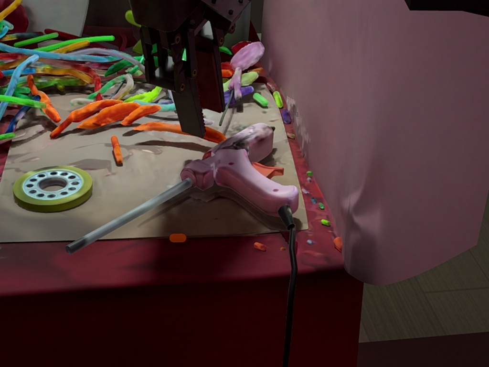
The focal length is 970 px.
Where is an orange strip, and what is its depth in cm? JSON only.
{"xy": [109, 113], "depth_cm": 93.7}
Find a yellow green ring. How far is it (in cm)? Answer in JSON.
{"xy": [30, 185], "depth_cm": 82.6}
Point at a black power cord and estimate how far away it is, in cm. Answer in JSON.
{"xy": [287, 338], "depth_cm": 73.5}
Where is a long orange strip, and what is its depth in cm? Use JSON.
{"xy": [159, 125], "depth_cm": 90.6}
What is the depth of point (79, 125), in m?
0.921
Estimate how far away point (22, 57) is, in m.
0.996
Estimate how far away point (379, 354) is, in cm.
179.6
